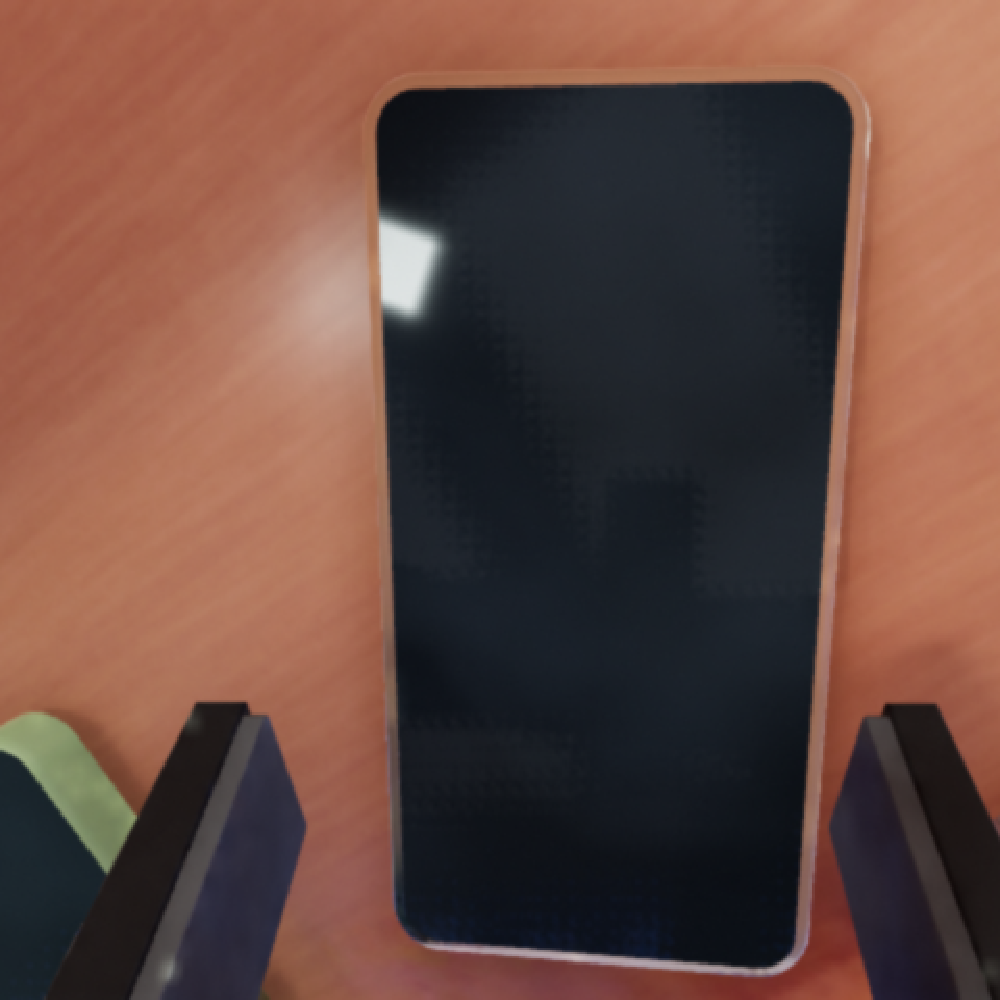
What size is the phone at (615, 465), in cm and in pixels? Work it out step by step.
Physical span: about 14.8 cm
Opposite edges: (615, 69), (615, 964)
Span in pixels = 964 - 69 = 895 px
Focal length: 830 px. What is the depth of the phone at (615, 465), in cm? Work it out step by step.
Distance = focal length * physical span / span in pixels = 830 * 14.8 / 895 = 13.7 cm
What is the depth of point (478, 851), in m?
0.148
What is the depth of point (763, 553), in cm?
13.2
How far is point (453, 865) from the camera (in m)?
0.150
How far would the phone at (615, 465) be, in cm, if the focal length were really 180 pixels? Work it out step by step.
Distance = focal length * physical span / span in pixels = 180 * 14.8 / 895 = 3.0 cm
